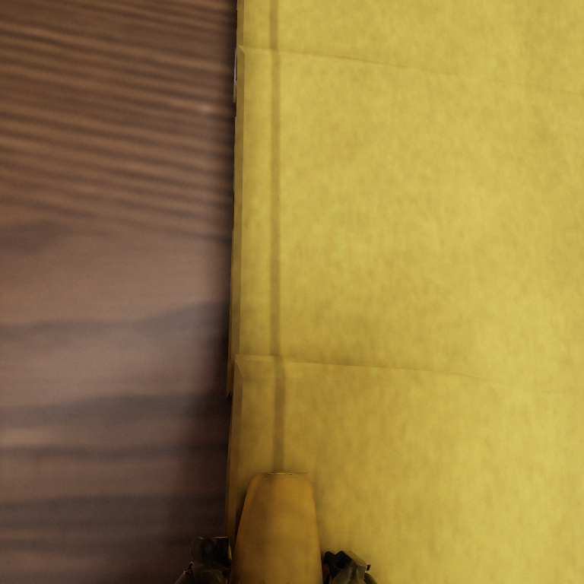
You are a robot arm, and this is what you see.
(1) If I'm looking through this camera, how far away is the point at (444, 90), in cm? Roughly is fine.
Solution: Estimated at 14 centimetres.
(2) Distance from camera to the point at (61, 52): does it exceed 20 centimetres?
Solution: Nope.
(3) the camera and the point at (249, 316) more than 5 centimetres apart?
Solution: Yep.
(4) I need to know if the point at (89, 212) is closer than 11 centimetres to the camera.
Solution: Nope.
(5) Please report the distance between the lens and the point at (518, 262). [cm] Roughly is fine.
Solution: 13 centimetres or so.
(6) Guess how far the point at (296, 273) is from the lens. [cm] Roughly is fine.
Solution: That's 12 centimetres.
